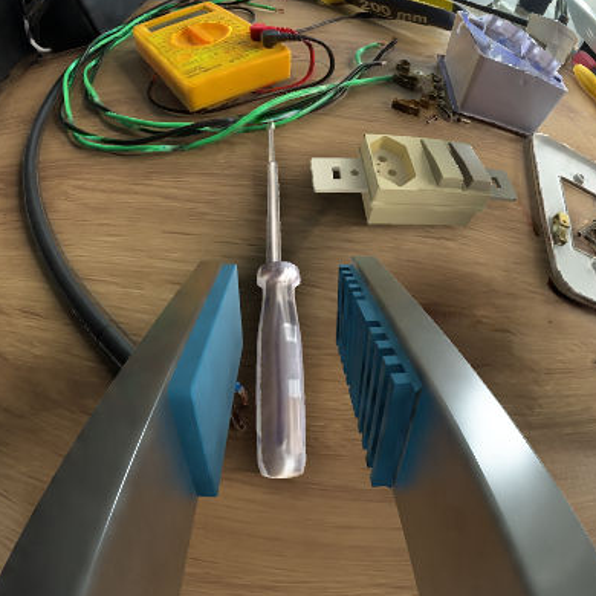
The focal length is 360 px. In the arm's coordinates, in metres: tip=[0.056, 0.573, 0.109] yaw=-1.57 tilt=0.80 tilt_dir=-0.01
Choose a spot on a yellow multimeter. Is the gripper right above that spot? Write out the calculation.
Yellow multimeter: pixel (223, 48)
Spot straight below the gripper: (287, 347)
Offset right in the image ≈ -0.033 m
Offset up in the image ≈ 0.186 m
Image right, in the arm's axes = (cos(yaw), sin(yaw)) = (cos(-1.57), sin(-1.57)) = (0.001, -1.000)
Image up, in the arm's axes = (-sin(yaw), cos(yaw)) = (1.000, 0.001)
Move = offset right × image right + offset up × image up = -0.033 × (0.001, -1.000) + 0.186 × (1.000, 0.001) = (0.186, 0.033) m
Target = tip + move = (0.056, 0.573) + (0.186, 0.033) = (0.242, 0.606) m
Length of the move = √(0.186² + 0.033²) = 0.189 m
Lined up (within 0.02 m)? 0.189 ≥ 0.02, so no
